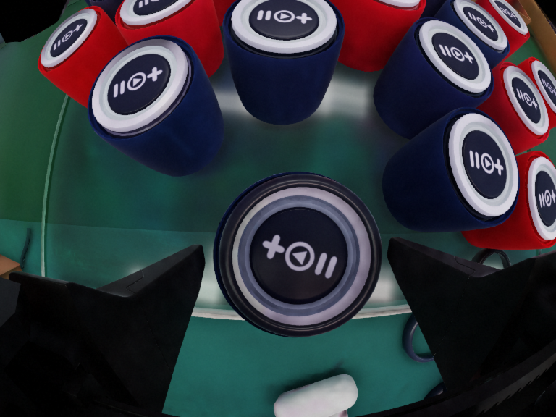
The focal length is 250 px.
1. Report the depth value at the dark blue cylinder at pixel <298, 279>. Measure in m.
0.116 meters
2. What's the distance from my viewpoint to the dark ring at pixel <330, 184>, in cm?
11.5 centimeters
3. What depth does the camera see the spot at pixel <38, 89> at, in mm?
259 millimeters
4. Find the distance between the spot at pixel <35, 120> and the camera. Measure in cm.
25.2 centimeters
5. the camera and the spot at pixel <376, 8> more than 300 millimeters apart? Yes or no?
No
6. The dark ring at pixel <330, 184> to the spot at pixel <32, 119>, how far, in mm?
470 millimeters
